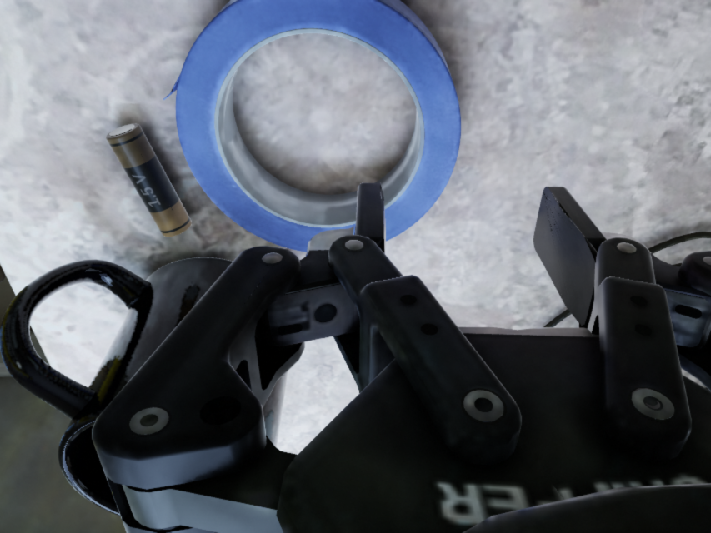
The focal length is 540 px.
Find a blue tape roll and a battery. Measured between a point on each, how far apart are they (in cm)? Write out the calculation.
Blue tape roll: pixel (222, 150), depth ≈ 20.9 cm
Battery: pixel (166, 211), depth ≈ 23.7 cm
Difference across the image ≈ 4.0 cm
Depth difference = 23.7 - 20.9 = 2.8 cm
Straight-line distance = √(difference across the image² + depth difference²) = √(4.0² + 2.8²) = 4.9 cm
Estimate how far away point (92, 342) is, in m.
0.300
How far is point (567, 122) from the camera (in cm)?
23.6
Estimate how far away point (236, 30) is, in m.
0.184
